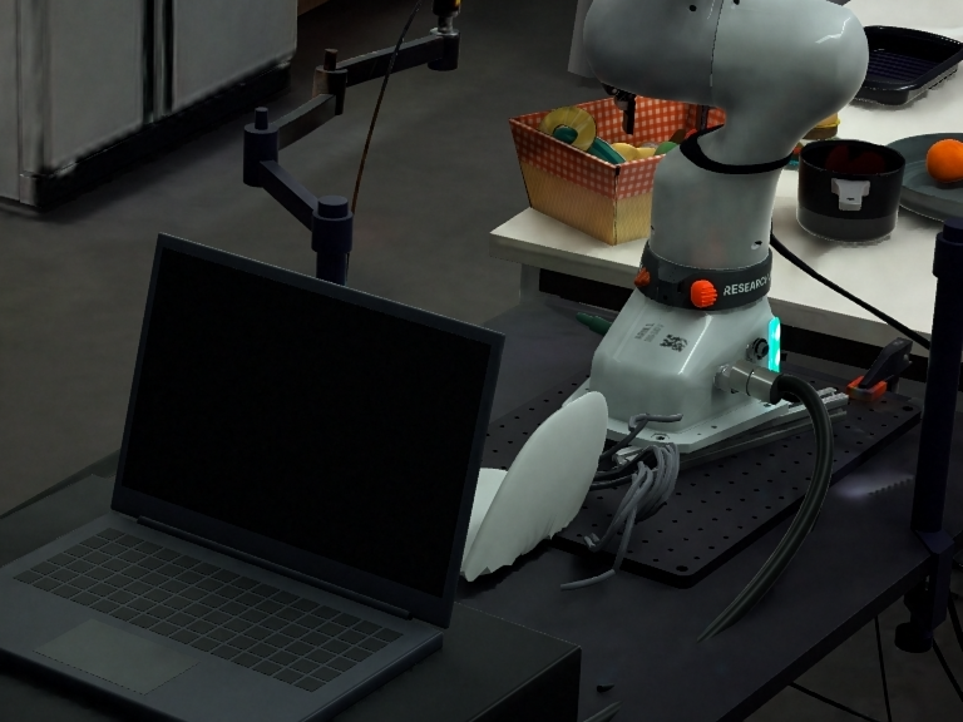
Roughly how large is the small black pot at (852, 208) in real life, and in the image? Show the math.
Actual size ~ 10.8 cm
Edge pixels: (797, 188), (900, 193)
Apparent size = sqrt((900 - 797)**2 + (193 - 188)**2) = 103 px
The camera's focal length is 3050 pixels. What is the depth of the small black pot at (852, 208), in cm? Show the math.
Depth = focal length * actual size / apparent size = 3050 * 10.8 / 103 = 319.8 cm
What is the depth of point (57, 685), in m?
2.167
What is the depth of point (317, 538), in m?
2.303
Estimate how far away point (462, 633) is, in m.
2.276
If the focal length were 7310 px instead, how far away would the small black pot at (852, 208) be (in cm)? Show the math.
Depth = focal length * actual size / apparent size = 7310 * 10.8 / 103 = 766.5 cm
